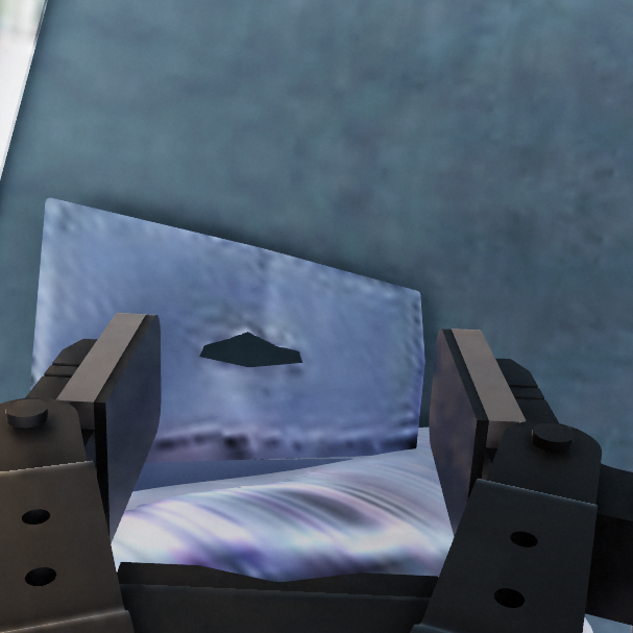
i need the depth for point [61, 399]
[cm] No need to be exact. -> 12
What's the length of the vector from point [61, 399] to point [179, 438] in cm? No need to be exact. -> 6
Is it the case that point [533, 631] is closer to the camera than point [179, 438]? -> Yep.
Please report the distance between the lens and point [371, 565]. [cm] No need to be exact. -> 14
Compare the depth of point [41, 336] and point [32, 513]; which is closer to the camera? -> point [32, 513]
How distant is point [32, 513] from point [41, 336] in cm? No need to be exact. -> 10
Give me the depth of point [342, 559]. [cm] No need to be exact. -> 14
